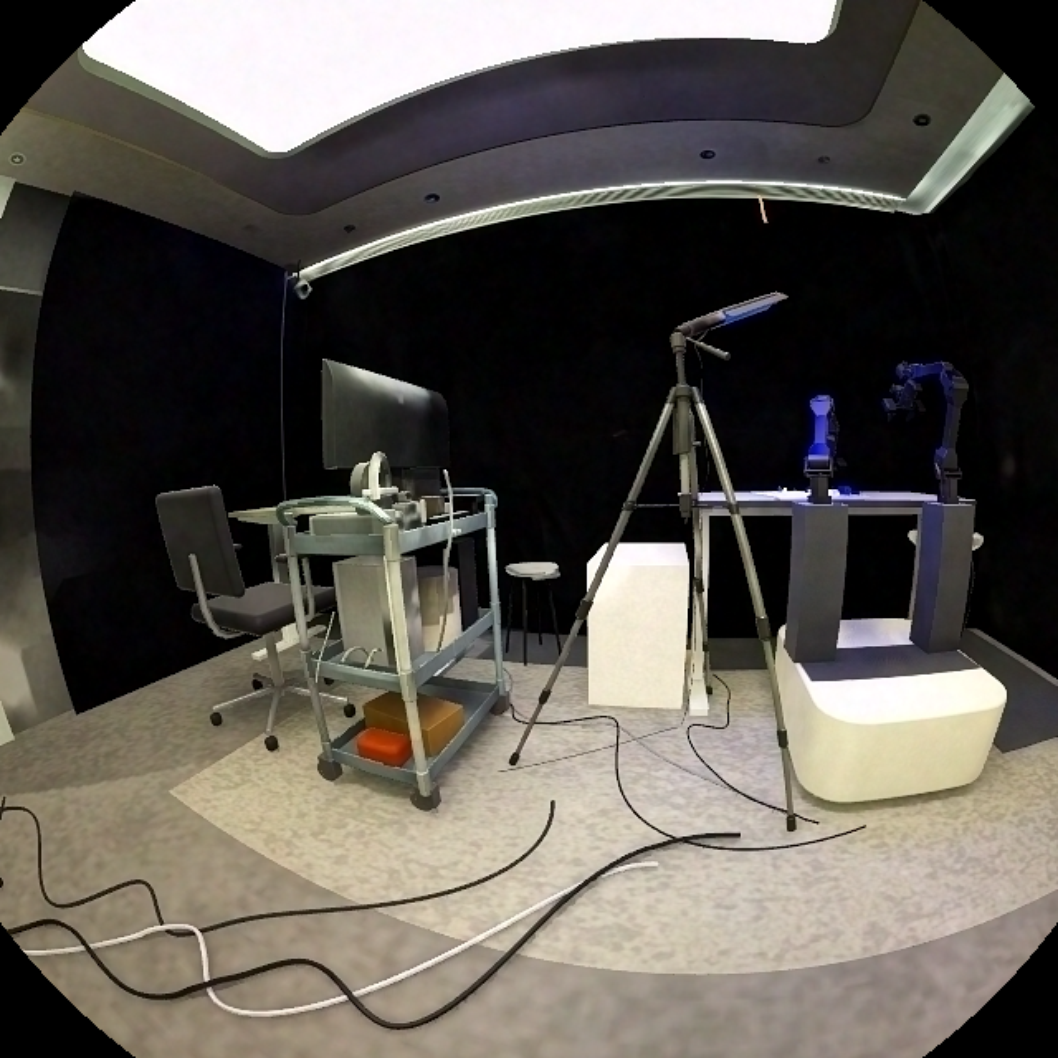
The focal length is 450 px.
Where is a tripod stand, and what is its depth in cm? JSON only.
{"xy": [734, 313], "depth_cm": 119.4}
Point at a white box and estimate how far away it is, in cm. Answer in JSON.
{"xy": [645, 657], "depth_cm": 156.6}
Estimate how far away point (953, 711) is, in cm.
70.6
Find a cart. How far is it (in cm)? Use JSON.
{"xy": [359, 539], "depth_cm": 99.4}
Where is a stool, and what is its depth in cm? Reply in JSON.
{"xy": [548, 571], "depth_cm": 203.9}
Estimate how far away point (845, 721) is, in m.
0.829
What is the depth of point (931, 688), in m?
0.834
